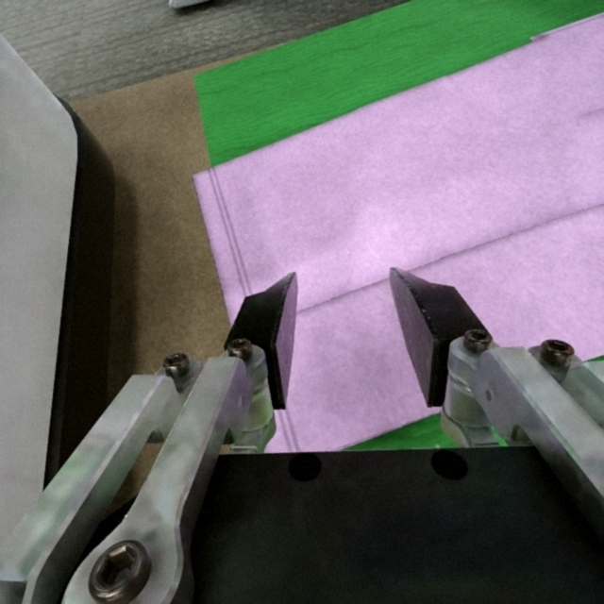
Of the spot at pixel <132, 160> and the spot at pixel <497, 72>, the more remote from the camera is the spot at pixel <132, 160>.
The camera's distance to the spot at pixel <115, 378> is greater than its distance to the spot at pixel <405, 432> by 141 millimetres.
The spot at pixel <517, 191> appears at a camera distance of 228 millimetres.
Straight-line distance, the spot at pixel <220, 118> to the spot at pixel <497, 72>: 223 millimetres.
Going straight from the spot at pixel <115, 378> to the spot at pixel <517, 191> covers 355 millimetres.
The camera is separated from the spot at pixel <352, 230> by 237 millimetres.
